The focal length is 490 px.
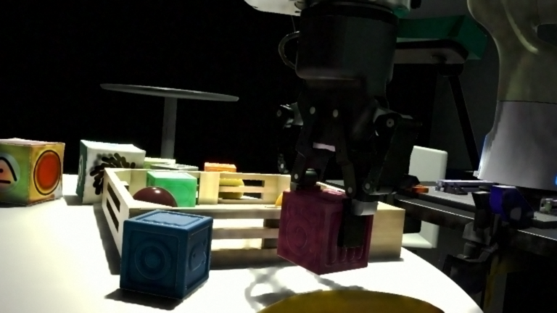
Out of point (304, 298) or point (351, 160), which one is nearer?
point (304, 298)

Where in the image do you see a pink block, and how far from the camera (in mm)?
(300, 234), 369 mm

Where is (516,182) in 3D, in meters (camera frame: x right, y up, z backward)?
(0.393, -0.044, -0.801)

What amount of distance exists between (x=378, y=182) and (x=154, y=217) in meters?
0.18

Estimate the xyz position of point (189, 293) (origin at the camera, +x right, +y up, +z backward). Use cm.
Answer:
(-6.9, -10.7, -37.9)

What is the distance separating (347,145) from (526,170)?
573mm

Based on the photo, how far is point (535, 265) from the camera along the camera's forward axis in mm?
904

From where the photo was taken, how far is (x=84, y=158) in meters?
0.68

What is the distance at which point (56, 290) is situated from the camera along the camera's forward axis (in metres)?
0.36

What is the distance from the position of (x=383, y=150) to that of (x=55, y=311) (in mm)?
245

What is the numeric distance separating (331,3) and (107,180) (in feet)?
1.30

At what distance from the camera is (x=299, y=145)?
0.39m

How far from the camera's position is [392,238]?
1.763 feet

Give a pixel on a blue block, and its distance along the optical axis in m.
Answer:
(174, 255), 0.365 m

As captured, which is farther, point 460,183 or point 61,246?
point 460,183

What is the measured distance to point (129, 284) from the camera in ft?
1.23

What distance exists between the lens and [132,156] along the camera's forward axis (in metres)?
0.69

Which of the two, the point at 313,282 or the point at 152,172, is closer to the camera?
the point at 313,282

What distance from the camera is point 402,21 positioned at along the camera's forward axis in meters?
0.37
